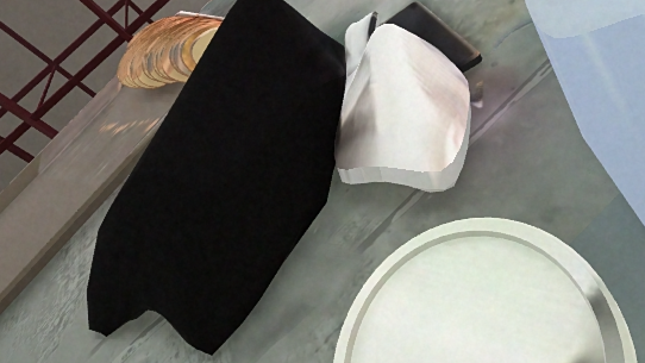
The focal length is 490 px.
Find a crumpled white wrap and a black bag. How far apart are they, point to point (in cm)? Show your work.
Crumpled white wrap: at (396, 81), depth ≈ 39.4 cm
Black bag: at (242, 124), depth ≈ 42.0 cm
Gap across the image ≈ 13.6 cm
Depth gap = 42.0 - 39.4 = 2.6 cm
Straight-line distance = √(gap across the image² + depth gap²) = √(13.6² + 2.6²) = 13.8 cm
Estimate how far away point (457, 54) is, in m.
0.43
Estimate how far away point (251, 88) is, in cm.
44.3
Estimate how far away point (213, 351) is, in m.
0.38
